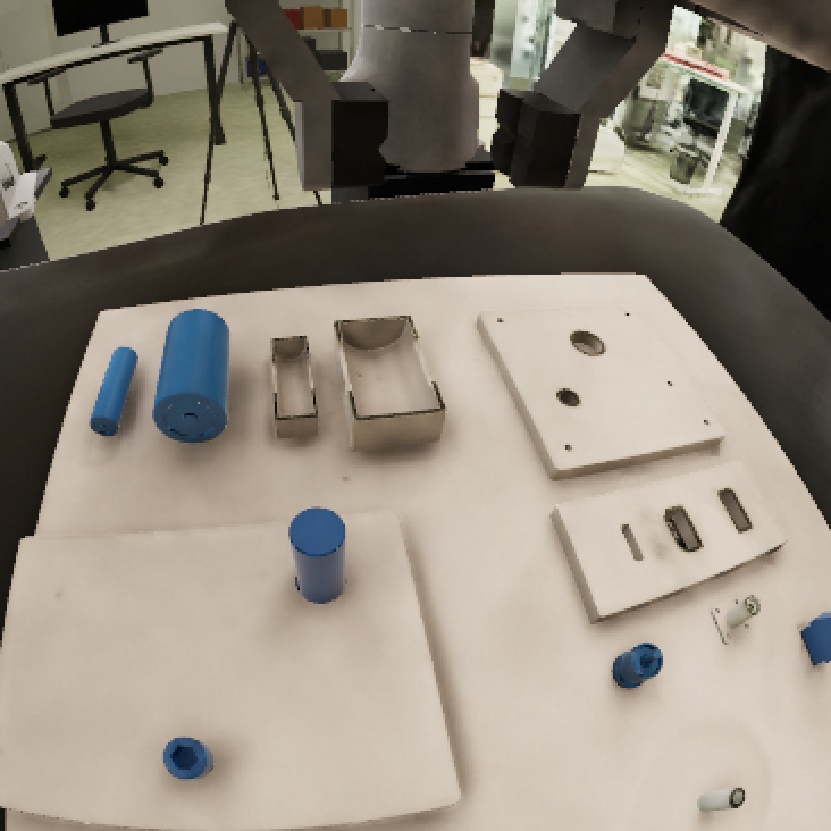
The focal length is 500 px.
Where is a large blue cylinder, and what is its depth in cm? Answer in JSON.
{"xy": [185, 346], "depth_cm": 21.6}
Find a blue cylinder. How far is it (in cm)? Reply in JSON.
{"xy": [325, 568], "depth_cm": 13.8}
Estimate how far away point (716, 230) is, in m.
0.421
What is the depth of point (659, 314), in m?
0.293
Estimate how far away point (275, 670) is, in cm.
14.0
